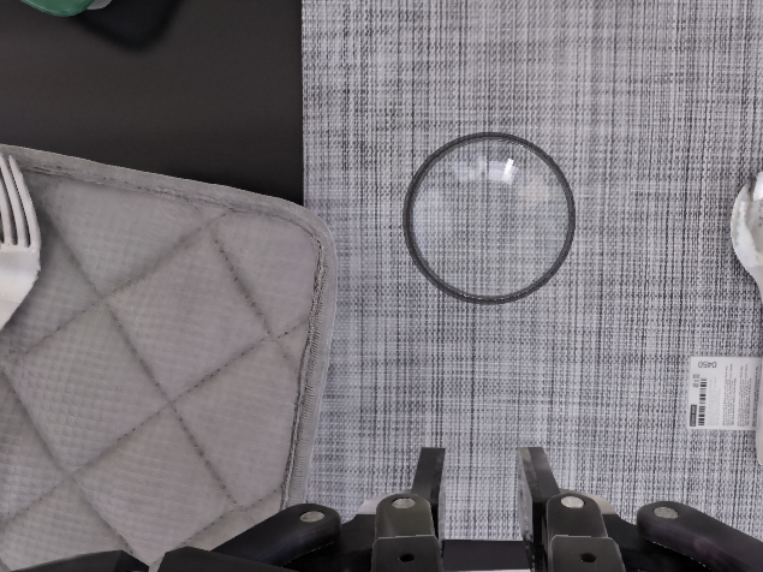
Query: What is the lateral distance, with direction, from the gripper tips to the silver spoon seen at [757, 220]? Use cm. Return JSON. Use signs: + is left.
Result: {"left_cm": -16.7}
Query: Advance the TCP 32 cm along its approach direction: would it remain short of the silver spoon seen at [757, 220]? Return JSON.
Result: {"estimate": false}
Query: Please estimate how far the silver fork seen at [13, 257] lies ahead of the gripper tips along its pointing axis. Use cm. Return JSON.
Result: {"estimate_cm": 8.5}
